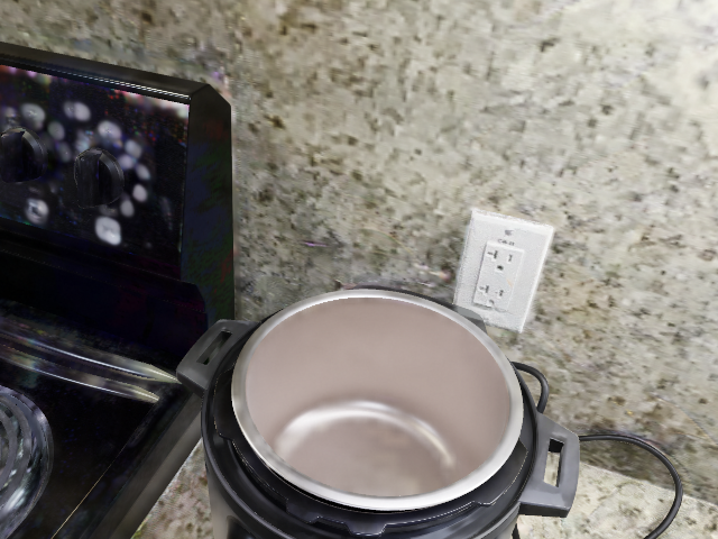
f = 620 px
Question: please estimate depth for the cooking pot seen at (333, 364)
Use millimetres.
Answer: 539 mm

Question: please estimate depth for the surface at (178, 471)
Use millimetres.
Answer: 602 mm

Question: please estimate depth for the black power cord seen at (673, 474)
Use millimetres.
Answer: 590 mm

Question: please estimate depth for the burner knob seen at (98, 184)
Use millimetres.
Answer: 487 mm

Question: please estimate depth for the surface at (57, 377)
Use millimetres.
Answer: 605 mm

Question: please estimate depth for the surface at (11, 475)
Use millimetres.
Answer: 548 mm

